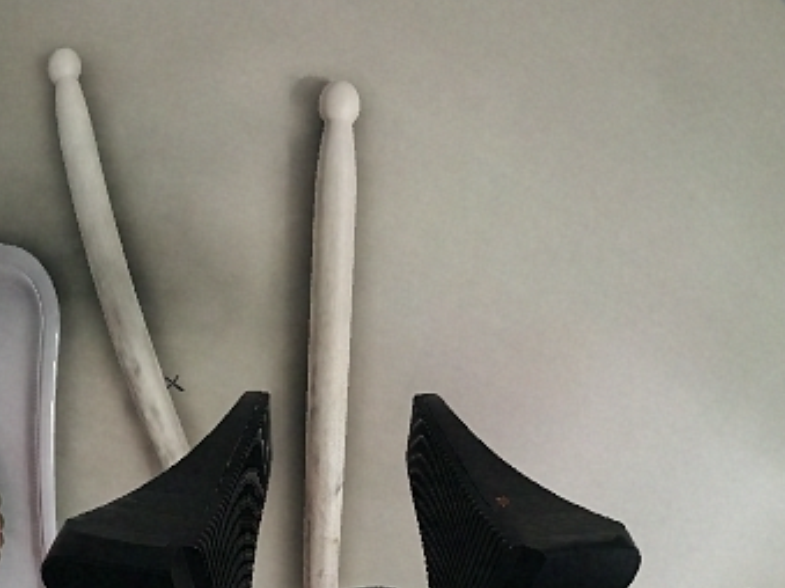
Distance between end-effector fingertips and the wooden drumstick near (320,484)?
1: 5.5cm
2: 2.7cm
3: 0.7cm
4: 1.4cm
1: 5.5cm

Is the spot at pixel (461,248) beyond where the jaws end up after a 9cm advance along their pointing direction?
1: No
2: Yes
1: No

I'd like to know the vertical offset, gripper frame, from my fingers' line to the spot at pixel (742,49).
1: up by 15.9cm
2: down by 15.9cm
1: up by 15.9cm

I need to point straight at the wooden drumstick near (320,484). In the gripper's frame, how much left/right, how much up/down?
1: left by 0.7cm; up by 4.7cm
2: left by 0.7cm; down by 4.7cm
2: left by 0.7cm; down by 4.7cm

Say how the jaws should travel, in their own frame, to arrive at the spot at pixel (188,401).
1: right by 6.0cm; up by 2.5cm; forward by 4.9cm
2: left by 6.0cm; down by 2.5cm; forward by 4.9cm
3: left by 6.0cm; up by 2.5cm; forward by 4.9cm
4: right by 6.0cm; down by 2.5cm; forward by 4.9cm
2: left by 6.0cm; down by 2.5cm; forward by 4.9cm

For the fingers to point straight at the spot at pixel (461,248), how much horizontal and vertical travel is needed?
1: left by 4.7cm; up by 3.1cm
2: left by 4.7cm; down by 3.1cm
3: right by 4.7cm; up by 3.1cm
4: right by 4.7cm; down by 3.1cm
3: right by 4.7cm; up by 3.1cm

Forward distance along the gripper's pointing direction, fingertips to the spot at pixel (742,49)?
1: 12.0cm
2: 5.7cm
1: 12.0cm

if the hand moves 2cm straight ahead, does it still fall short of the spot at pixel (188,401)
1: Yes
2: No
1: Yes

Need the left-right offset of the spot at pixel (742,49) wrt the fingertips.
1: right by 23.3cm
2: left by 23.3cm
1: right by 23.3cm

